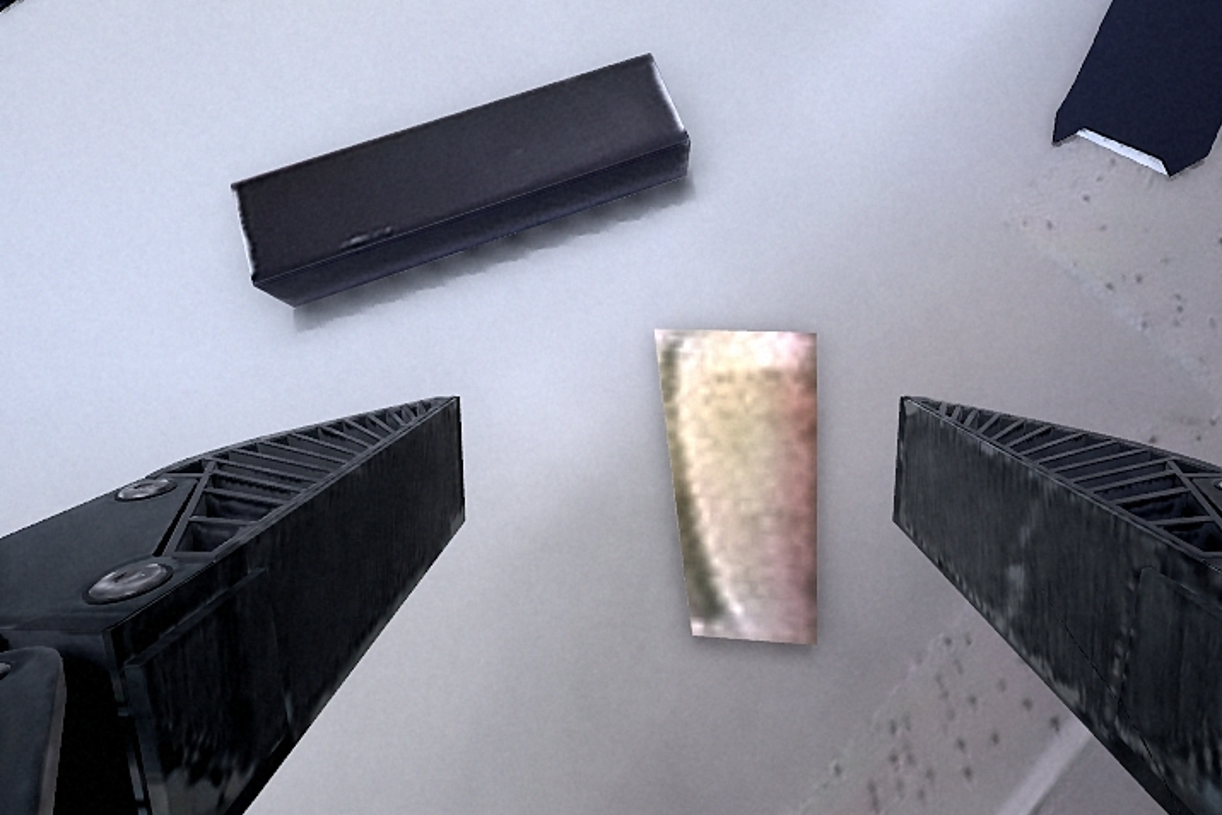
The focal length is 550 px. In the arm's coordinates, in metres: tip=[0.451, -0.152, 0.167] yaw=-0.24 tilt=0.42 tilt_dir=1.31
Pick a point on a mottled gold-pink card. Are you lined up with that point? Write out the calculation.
Mottled gold-pink card: pixel (768, 545)
Spot straight below the gripper: (668, 455)
Gap right in the picture ≈ 0.033 m
Gap up in the picture ≈ -0.030 m
Picture right, in the arm's axes = (cos(yaw), sin(yaw)) = (cos(-0.24), sin(-0.24)) = (0.971, -0.238)
Picture up, in the arm's axes = (-sin(yaw), cos(yaw)) = (0.238, 0.971)
Move = gap right * picture right + gap up * picture up = 0.033 * (0.971, -0.238) + (-0.030) * (0.238, 0.971) = (0.025, -0.037) m
Target = tip + move = (0.451, -0.152) + (0.025, -0.037) = (0.476, -0.189) m
Distance to move = sqrt(0.025^2 + (-0.037)^2) = 0.045 m
Lined up (within 0.02 m)? 0.045 >= 0.02, so no
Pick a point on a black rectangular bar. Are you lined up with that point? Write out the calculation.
Black rectangular bar: pixel (563, 163)
Spot straight below the gripper: (668, 455)
Gap right in the picture ≈ -0.037 m
Gap up in the picture ≈ 0.100 m
Picture right, in the arm's axes = (cos(yaw), sin(yaw)) = (cos(-0.24), sin(-0.24)) = (0.971, -0.238)
Picture up, in the arm's axes = (-sin(yaw), cos(yaw)) = (0.238, 0.971)
Move = gap right * picture right + gap up * picture up = -0.037 * (0.971, -0.238) + 0.100 * (0.238, 0.971) = (-0.012, 0.106) m
Target = tip + move = (0.451, -0.152) + (-0.012, 0.106) = (0.439, -0.046) m
Distance to move = sqrt((-0.012)^2 + 0.106^2) = 0.107 m
Lined up (within 0.02 m)? 0.107 >= 0.02, so no
